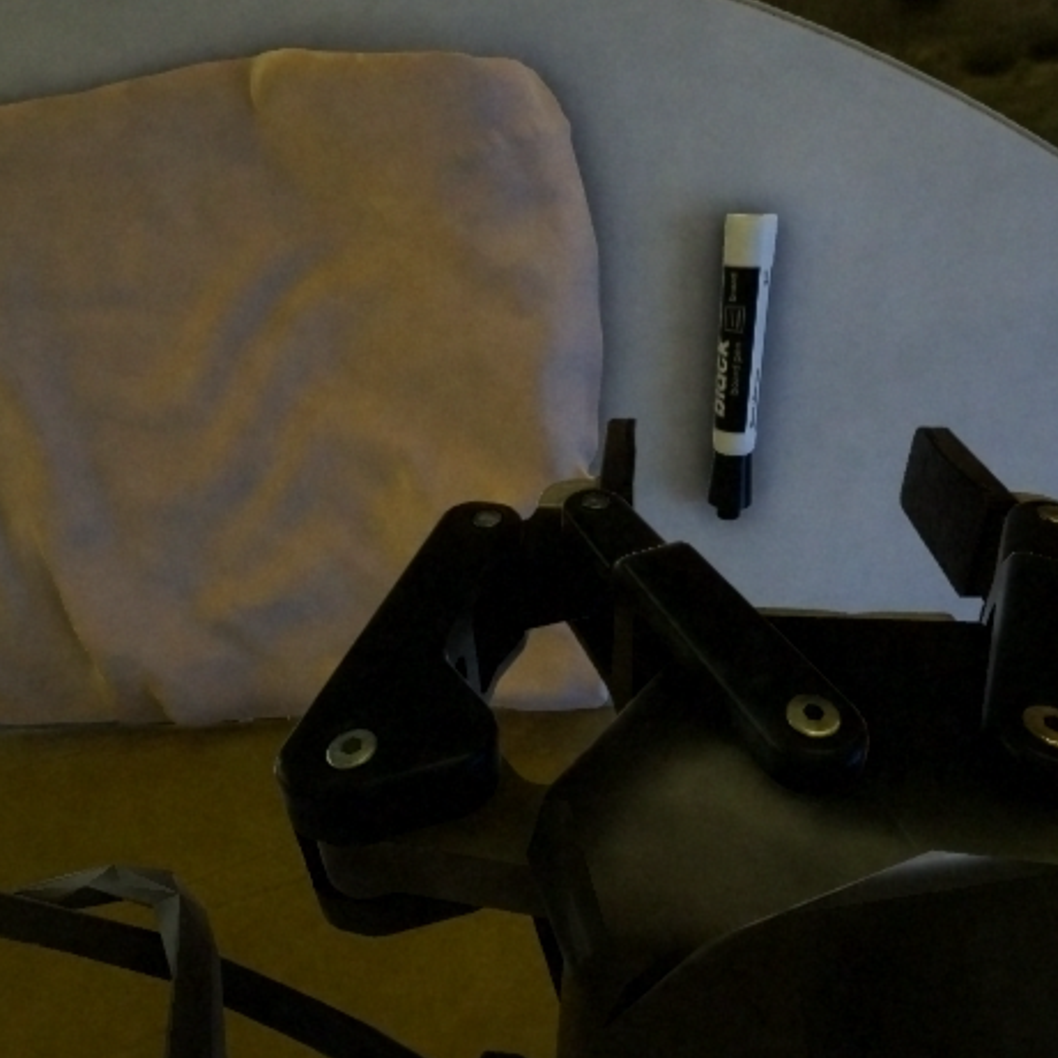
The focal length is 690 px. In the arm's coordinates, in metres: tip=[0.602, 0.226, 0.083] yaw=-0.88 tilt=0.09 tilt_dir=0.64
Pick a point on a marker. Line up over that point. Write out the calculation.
Marker: pixel (755, 293)
Spot straight below the gripper: (718, 348)
Gap right in the image ≈ 0.011 m
Gap up in the image ≈ 0.022 m
Image right, in the arm's axes = (cos(yaw), sin(yaw)) = (cos(-0.88), sin(-0.88)) = (0.637, -0.771)
Image up, in the arm's axes = (-sin(yaw), cos(yaw)) = (0.771, 0.637)
Move = gap right · image right + gap up · image up = 0.011 · (0.637, -0.771) + 0.022 · (0.771, 0.637) = (0.024, 0.006) m
Goal = tip + move = (0.602, 0.226) + (0.024, 0.006) = (0.626, 0.232) m
Distance to move = √(0.024² + 0.006²) = 0.025 m
Lined up before moving (within 0.02 m)? 0.025 ≥ 0.02, so no
